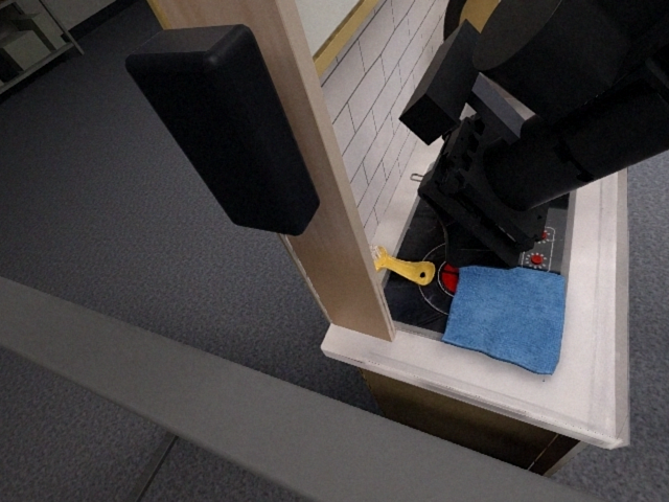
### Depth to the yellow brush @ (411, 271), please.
~44.5 cm

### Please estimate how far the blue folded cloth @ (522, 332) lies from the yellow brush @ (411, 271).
~13.7 cm

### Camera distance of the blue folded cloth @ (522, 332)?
~36.2 cm

